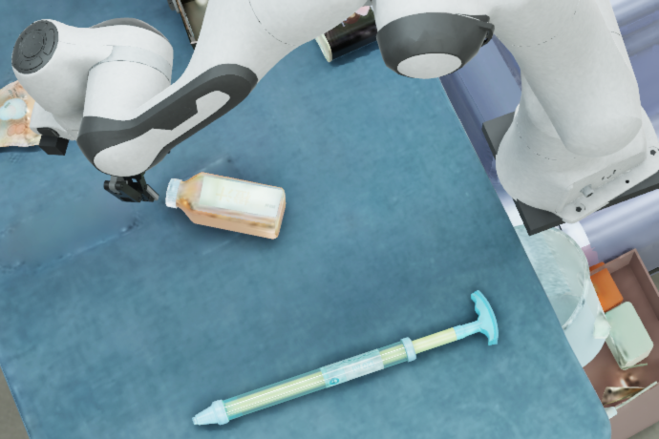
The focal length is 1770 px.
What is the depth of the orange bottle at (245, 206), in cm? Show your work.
Actual span ~ 14.7 cm
Endpoints: (177, 193), (283, 214)
Span in the image = sqrt((283 - 177)**2 + (214 - 193)**2) = 108 px
Depth = focal length * actual span / span in the image = 1770 * 14.7 / 108 = 240.9 cm
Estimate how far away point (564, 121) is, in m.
2.06
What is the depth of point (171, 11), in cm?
253.6
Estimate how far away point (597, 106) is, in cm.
203.7
